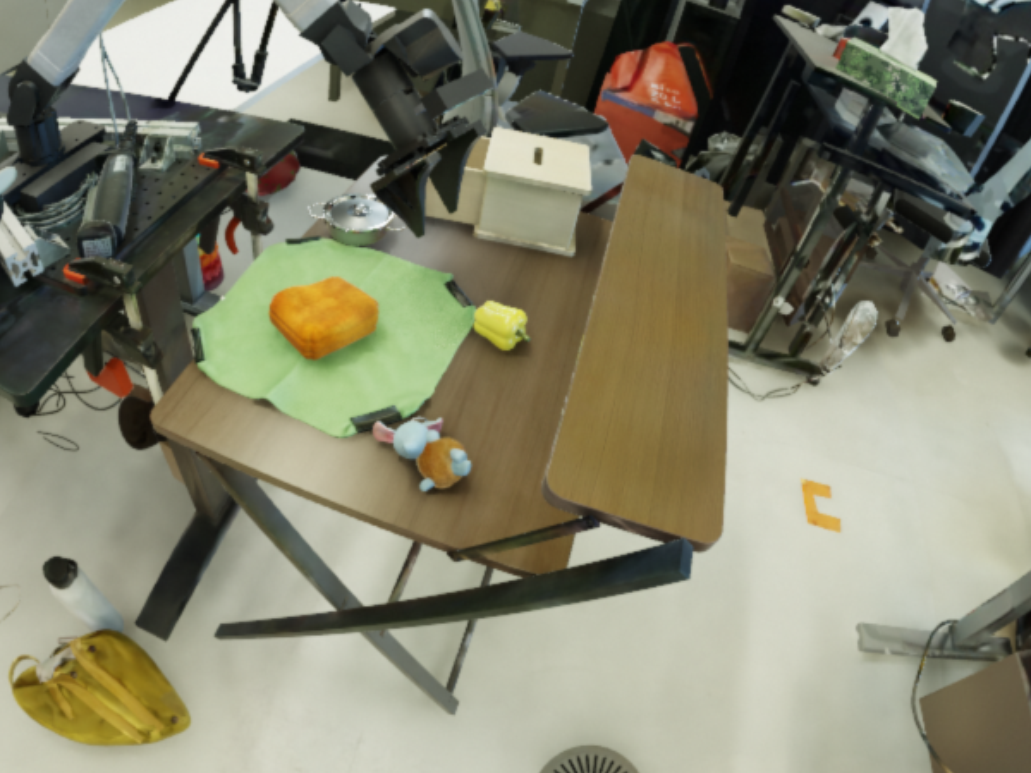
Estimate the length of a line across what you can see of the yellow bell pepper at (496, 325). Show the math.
True size ≈ 6.2 cm
Edges: (474, 318), (525, 334)
Apparent size = √((525 − 474)² + (334 − 318)²) = 53 px
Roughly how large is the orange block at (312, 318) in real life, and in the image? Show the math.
True size ≈ 10.6 cm
Edges: (281, 334), (365, 292)
Apparent size = √((365 − 281)² + (334 − 292)²) = 94 px
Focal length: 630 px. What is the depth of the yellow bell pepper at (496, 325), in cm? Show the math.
Depth = focal length × true size ÷ apparent size = 630 × 6.2 ÷ 53 = 73.7 cm
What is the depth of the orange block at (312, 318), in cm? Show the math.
Depth = focal length × true size ÷ apparent size = 630 × 10.6 ÷ 94 = 71.0 cm
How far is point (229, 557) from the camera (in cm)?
117.0
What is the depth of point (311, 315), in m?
0.659
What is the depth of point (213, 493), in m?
1.114
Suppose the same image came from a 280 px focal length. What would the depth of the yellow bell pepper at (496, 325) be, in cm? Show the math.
Depth = focal length × true size ÷ apparent size = 280 × 6.2 ÷ 53 = 32.8 cm
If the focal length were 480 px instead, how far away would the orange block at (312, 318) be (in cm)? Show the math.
Depth = focal length × true size ÷ apparent size = 480 × 10.6 ÷ 94 = 54.1 cm
